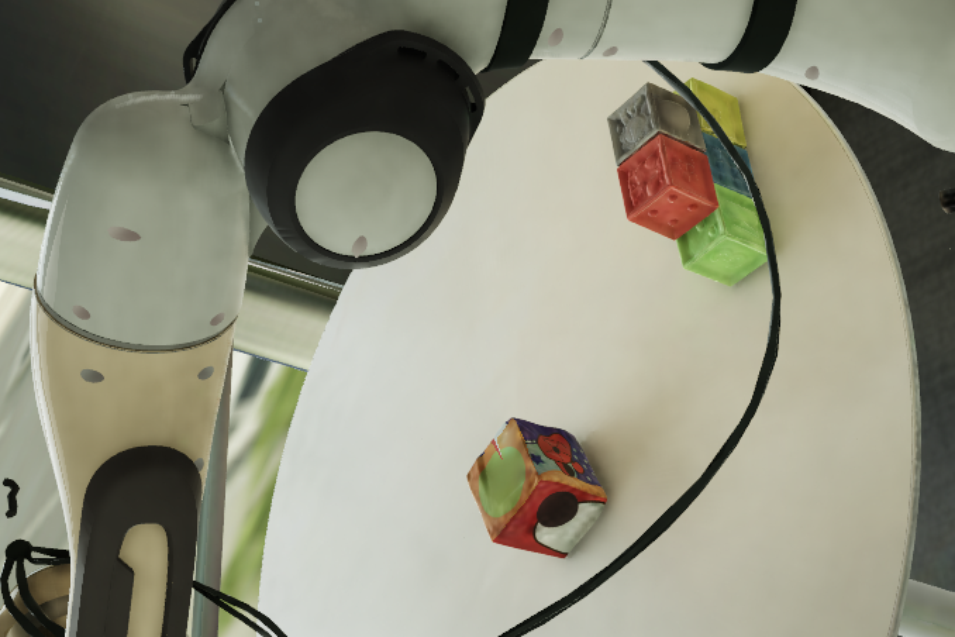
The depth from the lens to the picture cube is 1.5 m.
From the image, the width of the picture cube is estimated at 0.1 m.
